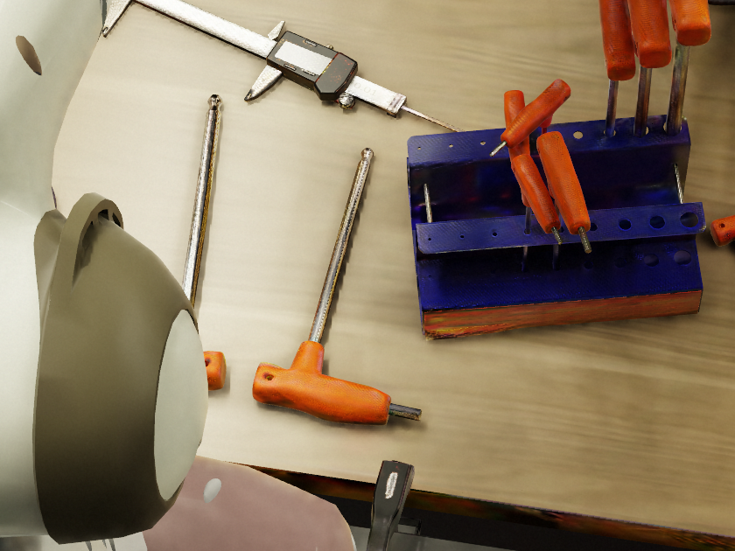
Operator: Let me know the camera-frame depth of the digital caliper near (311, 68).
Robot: 1.86 meters
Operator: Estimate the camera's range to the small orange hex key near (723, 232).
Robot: 1.79 meters
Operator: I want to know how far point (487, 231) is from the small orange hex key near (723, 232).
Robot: 0.18 meters
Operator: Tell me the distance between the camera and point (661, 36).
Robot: 1.62 meters
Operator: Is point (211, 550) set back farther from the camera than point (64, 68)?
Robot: Yes
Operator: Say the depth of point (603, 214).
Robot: 1.72 meters
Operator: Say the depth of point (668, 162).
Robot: 1.76 meters
